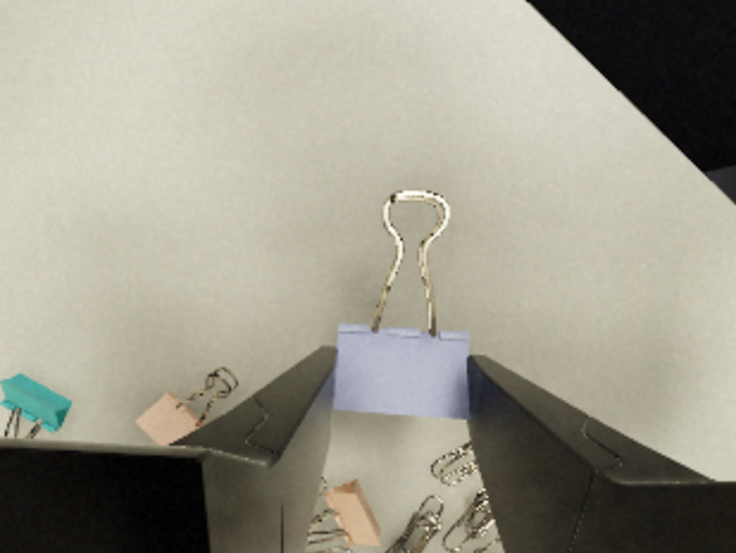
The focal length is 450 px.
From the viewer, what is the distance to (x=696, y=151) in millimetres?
846

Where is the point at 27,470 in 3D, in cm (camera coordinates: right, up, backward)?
(-2.7, -1.6, -3.3)

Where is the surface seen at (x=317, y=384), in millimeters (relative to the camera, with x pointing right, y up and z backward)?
(-10, -21, -80)

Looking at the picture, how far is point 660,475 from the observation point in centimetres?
5.7

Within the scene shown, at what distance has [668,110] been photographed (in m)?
0.843

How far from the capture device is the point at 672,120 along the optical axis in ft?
2.767

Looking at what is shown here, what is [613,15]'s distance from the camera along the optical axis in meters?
0.835

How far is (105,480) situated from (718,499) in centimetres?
5.3

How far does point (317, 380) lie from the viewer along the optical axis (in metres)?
0.082

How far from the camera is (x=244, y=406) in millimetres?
69

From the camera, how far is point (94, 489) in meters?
0.034
